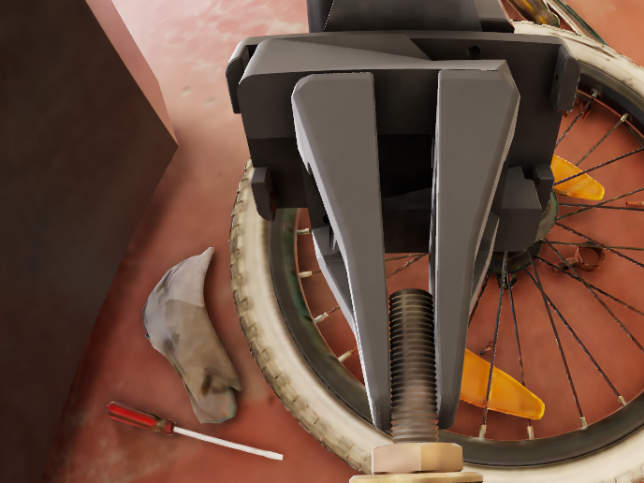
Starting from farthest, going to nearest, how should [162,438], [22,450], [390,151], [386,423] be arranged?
[162,438], [22,450], [390,151], [386,423]

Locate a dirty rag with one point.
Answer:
(172, 332)

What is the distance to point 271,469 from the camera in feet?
1.08

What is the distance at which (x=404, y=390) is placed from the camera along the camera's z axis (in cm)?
9.7

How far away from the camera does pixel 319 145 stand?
115mm

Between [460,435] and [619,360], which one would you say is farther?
[619,360]

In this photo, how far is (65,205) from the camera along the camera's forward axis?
310 millimetres

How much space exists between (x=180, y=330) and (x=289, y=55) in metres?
0.26

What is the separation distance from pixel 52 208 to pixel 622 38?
50.7 cm

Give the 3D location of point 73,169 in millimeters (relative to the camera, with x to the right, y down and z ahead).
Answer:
(-159, -45, 308)

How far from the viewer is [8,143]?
253 mm

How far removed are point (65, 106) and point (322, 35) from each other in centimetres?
21.2

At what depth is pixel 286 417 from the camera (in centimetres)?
34.3

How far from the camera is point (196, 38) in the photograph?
51.7 cm

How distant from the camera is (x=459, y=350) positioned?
95 mm

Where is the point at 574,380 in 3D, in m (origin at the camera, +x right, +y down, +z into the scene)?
(0.167, 0.095, 0.314)

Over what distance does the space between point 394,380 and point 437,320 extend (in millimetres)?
15

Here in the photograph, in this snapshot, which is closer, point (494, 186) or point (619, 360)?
point (494, 186)
